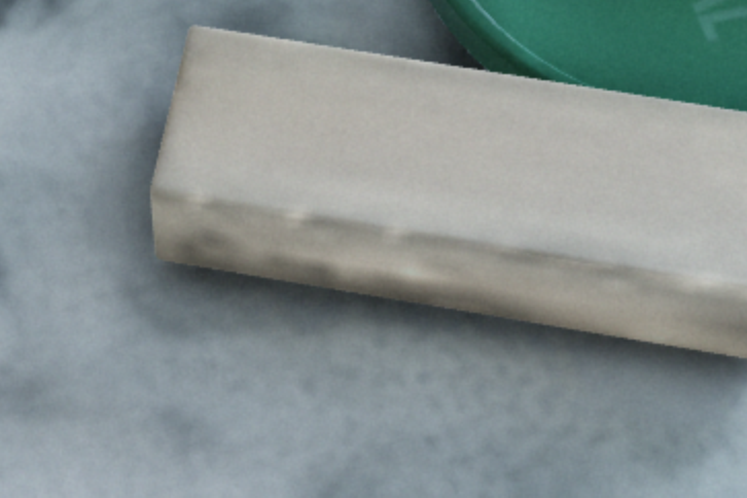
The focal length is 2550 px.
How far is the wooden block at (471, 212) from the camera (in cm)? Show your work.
Real span ≈ 2.9 cm
Opposite edges: (456, 308), (495, 72)
Apparent span = √((495 - 456)² + (308 - 72)²) = 239 px
Depth = focal length × real span / apparent span = 2550 × 2.9 / 239 = 30.9 cm
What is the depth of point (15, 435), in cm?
29.7
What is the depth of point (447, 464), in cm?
29.4
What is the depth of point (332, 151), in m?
0.300
